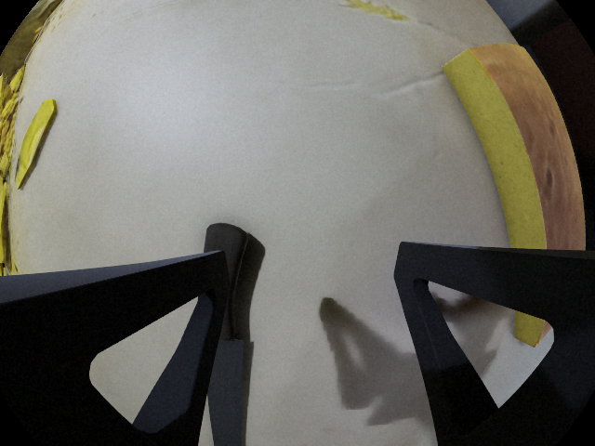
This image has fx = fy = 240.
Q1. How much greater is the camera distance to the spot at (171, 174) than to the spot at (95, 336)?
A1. It's 11.4 centimetres deeper.

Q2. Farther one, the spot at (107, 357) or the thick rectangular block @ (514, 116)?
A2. The spot at (107, 357) is the more distant one.

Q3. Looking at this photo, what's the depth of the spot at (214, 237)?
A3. The spot at (214, 237) sits about 12.0 centimetres away.

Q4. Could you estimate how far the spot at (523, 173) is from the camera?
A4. Its depth is about 10.5 centimetres.

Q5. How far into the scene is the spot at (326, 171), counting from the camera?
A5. Its depth is about 13.6 centimetres.

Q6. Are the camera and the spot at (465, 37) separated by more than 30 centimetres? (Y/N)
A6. N

